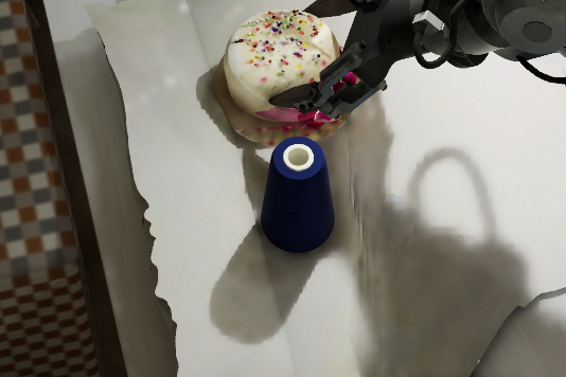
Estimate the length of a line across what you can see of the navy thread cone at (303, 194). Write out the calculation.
True size ≈ 5.4 cm
Opposite edges: (264, 194), (331, 194)
Size in pixels = 331 - 264 = 67 px
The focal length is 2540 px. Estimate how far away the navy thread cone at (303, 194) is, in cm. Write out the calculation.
Depth = focal length × true size / size in pixels = 2540 × 5.4 / 67 = 204.7 cm
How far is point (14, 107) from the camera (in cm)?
219.2
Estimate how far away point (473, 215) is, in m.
2.114
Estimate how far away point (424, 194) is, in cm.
212.8
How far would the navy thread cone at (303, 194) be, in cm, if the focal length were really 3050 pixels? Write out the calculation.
Depth = focal length × true size / size in pixels = 3050 × 5.4 / 67 = 245.8 cm
